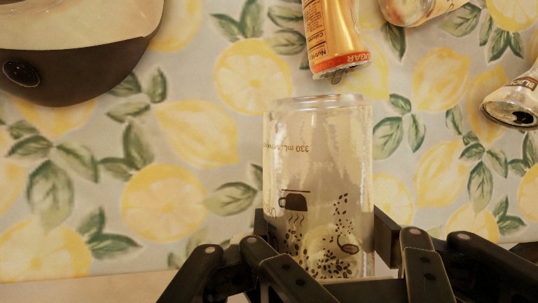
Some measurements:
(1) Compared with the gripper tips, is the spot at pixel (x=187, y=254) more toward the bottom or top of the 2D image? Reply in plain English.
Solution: The spot at pixel (x=187, y=254) is closer to the bottom edge than the gripper tips.
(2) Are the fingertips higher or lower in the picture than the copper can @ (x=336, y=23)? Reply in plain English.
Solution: The fingertips are lower in the picture.
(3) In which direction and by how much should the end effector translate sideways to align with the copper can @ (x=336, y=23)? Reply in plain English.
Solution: Just about 1.0 inches right.
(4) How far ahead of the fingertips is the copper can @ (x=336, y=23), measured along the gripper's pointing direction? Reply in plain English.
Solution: 2.1 inches along the approach axis.
